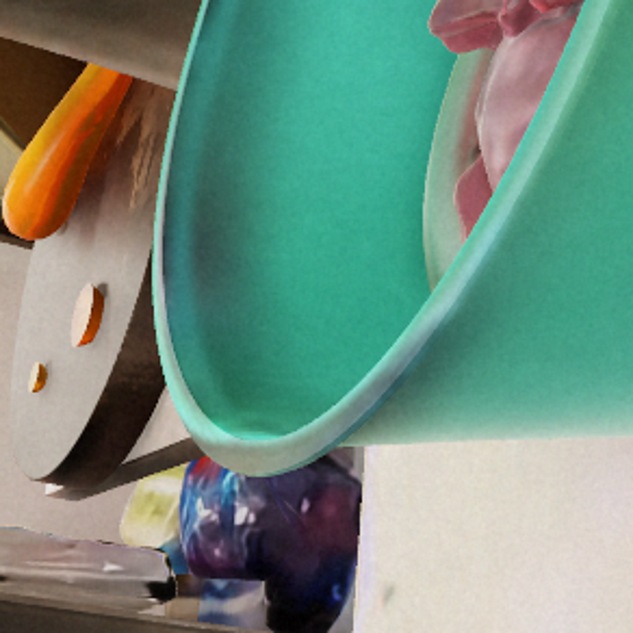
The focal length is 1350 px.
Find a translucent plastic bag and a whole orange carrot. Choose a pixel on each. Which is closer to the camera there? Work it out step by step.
Translucent plastic bag: pixel (31, 566), depth ≈ 182.9 cm
Whole orange carrot: pixel (61, 174), depth ≈ 102.8 cm
Depths: 102.8 < 182.9
Answer: whole orange carrot
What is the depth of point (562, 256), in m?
0.230
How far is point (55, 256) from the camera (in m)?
1.087
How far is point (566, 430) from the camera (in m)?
0.288
